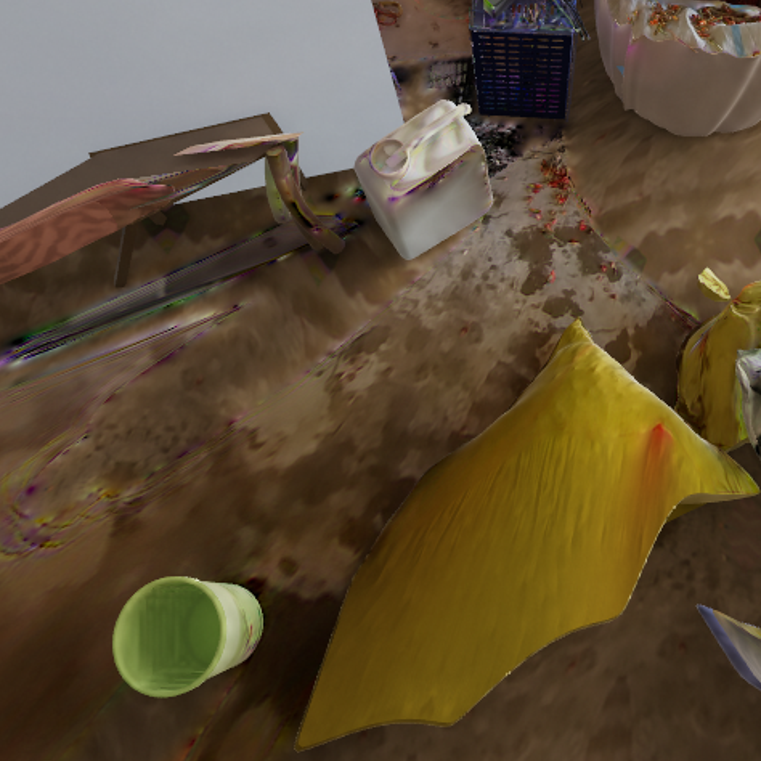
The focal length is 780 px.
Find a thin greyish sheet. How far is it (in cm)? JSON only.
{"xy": [739, 646], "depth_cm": 189.9}
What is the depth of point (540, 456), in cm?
201.6
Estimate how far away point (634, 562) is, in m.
1.898
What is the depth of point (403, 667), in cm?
188.6
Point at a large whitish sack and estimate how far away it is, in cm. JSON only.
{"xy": [700, 26], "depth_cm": 218.7}
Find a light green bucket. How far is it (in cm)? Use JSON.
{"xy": [223, 630], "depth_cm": 184.9}
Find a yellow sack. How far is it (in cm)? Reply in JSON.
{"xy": [716, 381], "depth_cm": 214.8}
